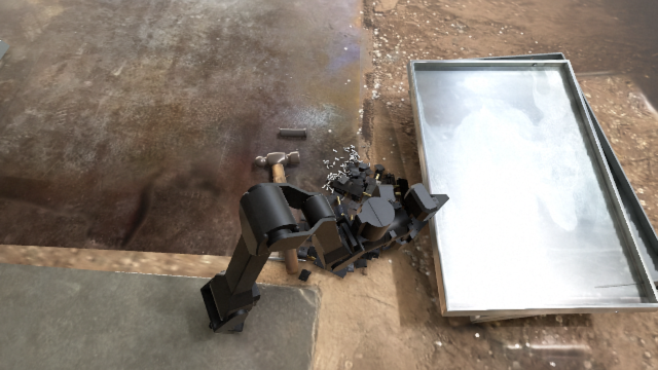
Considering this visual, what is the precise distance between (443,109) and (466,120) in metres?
0.059

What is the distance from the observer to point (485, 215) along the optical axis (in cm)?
83.8

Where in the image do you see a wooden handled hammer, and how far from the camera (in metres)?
[277,167], 0.971 metres

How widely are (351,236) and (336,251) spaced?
0.042 meters

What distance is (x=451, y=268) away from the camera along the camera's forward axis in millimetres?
786

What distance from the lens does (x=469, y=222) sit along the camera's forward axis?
83.0cm

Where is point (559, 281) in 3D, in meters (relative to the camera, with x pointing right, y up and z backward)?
(0.449, -0.187, -0.781)

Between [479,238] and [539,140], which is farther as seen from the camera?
[539,140]

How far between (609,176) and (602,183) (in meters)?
0.025

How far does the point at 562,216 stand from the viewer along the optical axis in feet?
2.766

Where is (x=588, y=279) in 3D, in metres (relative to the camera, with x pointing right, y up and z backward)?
(0.508, -0.184, -0.785)

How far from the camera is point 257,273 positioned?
613 millimetres

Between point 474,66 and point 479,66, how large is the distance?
13 millimetres

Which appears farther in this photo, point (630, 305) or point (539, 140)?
point (539, 140)

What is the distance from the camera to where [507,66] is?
40.32 inches

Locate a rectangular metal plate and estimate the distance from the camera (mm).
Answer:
(356, 190), 962 mm

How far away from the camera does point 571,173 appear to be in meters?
0.891

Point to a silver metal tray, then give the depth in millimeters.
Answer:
(511, 164), 896 millimeters

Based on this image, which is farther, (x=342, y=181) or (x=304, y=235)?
(x=342, y=181)

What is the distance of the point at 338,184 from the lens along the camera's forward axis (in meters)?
0.974
